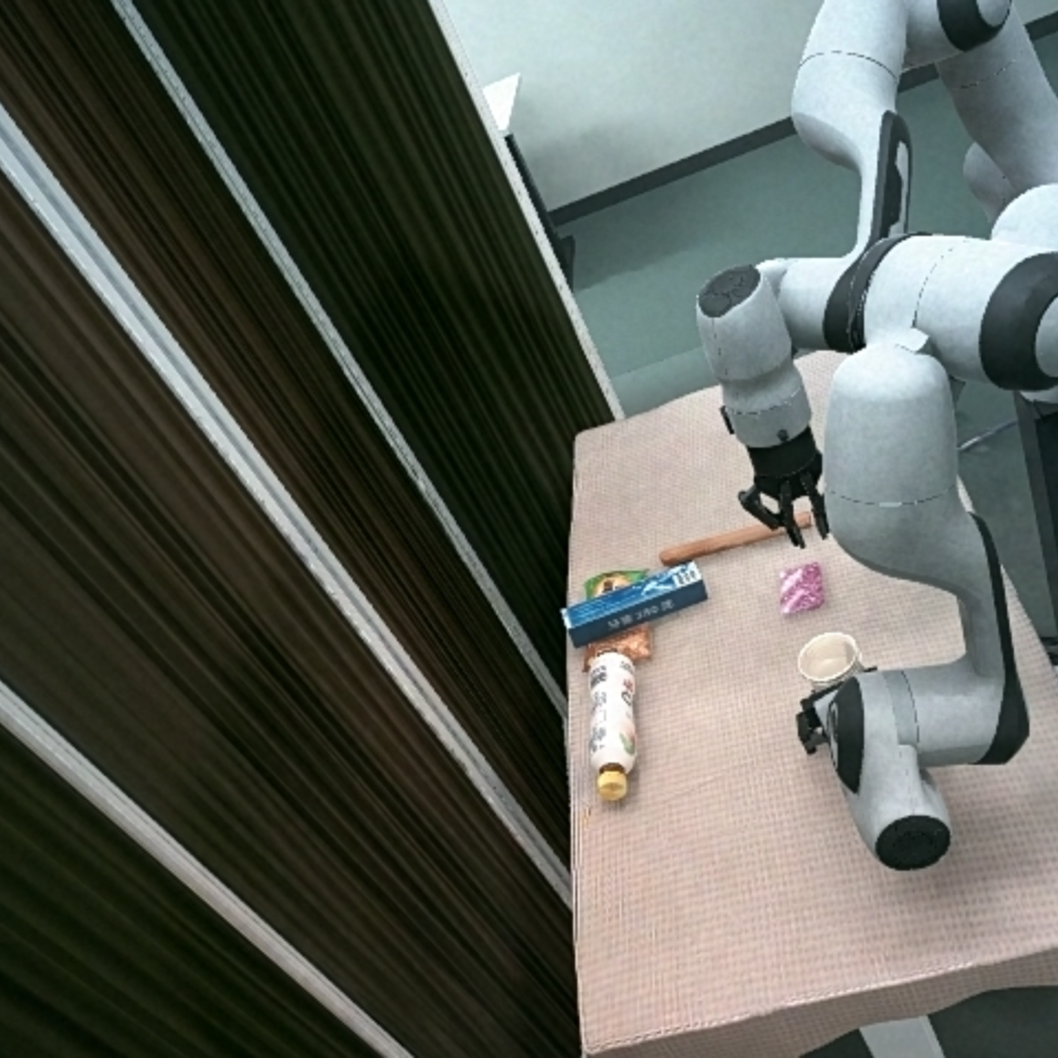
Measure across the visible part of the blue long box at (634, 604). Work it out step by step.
Real size ≈ 21.1 cm
Edge pixels: (566, 630), (702, 579)
Size in the image = √((702 - 566)² + (630 - 579)²) = 145 px
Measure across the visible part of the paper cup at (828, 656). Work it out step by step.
Real size ≈ 7.0 cm
Edge pixels: (807, 678), (848, 637)
Size in the image = √((848 - 807)² + (678 - 637)²) = 58 px
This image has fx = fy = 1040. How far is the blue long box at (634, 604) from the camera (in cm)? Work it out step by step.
Depth = focal length · real size / size in the image = 1040 · 21.1 / 145 = 151.3 cm
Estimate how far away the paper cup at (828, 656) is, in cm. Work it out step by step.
Depth = focal length · real size / size in the image = 1040 · 7.0 / 58 = 125.5 cm
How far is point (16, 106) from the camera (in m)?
1.118
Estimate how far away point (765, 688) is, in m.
1.368
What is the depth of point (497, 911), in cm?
159.4
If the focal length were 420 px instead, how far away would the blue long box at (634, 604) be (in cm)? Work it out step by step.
Depth = focal length · real size / size in the image = 420 · 21.1 / 145 = 61.1 cm
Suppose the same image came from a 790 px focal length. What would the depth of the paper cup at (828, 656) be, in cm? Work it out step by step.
Depth = focal length · real size / size in the image = 790 · 7.0 / 58 = 95.3 cm
